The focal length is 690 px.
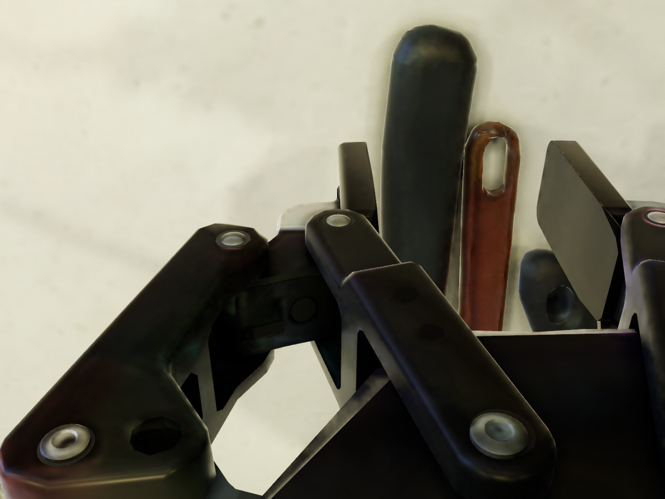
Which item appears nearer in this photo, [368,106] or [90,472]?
[90,472]

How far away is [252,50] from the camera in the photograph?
0.790 feet

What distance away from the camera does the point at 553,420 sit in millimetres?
86

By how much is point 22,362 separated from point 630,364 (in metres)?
0.288

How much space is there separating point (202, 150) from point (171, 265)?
0.156m

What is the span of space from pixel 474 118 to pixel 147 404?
0.645 feet

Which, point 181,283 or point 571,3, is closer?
point 181,283

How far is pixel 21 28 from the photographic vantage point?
0.237 m

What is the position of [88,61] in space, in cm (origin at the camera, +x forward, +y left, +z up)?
(24.3, 8.5, 6.6)

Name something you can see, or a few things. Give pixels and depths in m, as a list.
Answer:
- scraper (491,228): 0.270 m

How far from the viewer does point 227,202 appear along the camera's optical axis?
0.893 feet

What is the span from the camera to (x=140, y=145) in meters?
0.259

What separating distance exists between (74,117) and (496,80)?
15.3 centimetres

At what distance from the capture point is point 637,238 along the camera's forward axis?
0.387 feet

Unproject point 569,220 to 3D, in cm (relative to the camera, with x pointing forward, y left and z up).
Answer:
(15.0, -5.1, 0.6)

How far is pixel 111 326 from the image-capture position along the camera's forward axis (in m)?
0.098

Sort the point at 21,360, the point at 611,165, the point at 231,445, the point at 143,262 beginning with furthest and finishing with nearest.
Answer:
the point at 231,445, the point at 21,360, the point at 143,262, the point at 611,165

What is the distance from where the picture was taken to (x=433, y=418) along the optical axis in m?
0.078
